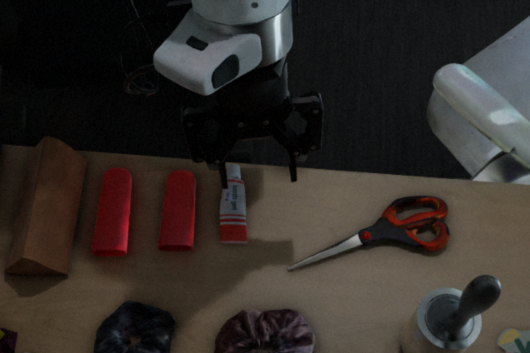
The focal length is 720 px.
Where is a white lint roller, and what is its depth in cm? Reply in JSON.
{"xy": [440, 334], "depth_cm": 72.5}
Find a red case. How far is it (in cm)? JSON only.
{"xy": [183, 201], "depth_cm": 88.7}
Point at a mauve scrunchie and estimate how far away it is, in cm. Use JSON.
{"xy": [285, 336], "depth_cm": 82.0}
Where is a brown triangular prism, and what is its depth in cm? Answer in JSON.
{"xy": [58, 182], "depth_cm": 86.5}
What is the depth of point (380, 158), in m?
1.800
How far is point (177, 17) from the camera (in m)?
0.712
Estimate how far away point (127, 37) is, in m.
1.698
